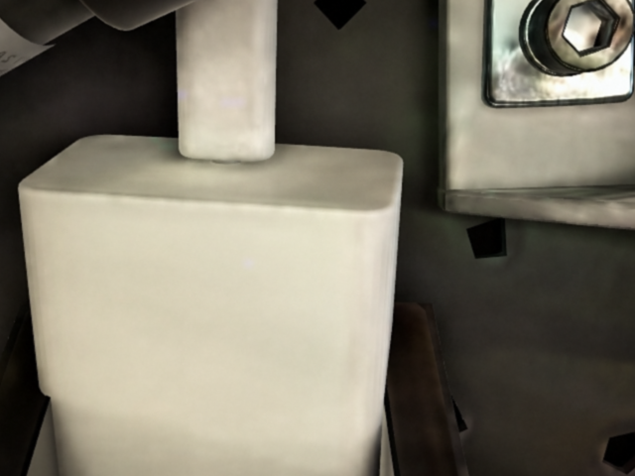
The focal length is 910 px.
point column 284, row 435 observed depth (centimeters): 9.3
lens-to-point column 283, row 146 distance (centimeters): 10.1
farther one between point column 40, row 452 and point column 471, row 322: point column 471, row 322
point column 283, row 146 ↔ point column 40, row 452 distance (centimeters): 4.1
point column 624, row 311 camera range (centimeters): 12.3
depth to point column 142, row 137 (centimeters): 10.4
3D distance between point column 80, row 404 and point column 624, row 311 (centimeters): 7.2
camera-to-point column 80, row 404 distance (centimeters): 9.5
